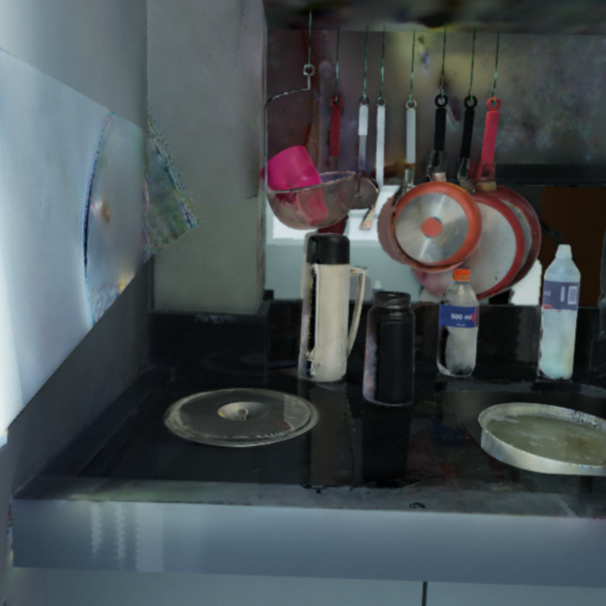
1. Is the red frying pan located at x=520, y=208 at less than 60 centimeters from the camera?
no
2. From the camera, how far is the large mesh strainer located at x=312, y=213 (centimetres)? No need to be exact.
85
3. Which object lies further away from the lens, the cylindrical container located at x=393, y=340 or the plastic bottle located at x=551, y=353?
plastic bottle
